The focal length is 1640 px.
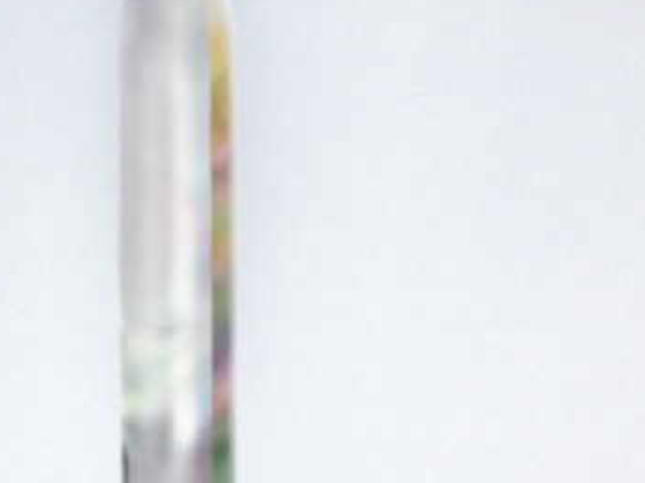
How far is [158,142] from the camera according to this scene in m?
0.118

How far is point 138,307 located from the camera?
0.408ft

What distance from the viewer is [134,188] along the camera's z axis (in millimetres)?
121

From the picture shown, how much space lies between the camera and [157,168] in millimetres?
119

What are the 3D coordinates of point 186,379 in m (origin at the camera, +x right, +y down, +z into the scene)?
(-0.010, 0.011, 0.126)

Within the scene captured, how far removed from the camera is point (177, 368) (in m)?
0.125

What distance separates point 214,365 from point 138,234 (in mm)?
12

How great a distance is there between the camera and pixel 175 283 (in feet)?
0.402

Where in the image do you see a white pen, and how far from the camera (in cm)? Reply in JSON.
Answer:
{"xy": [183, 181], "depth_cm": 11.9}

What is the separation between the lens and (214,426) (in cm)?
12.9

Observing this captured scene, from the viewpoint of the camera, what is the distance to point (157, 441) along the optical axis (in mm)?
128

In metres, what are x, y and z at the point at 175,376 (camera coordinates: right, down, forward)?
(-0.011, 0.010, 0.126)
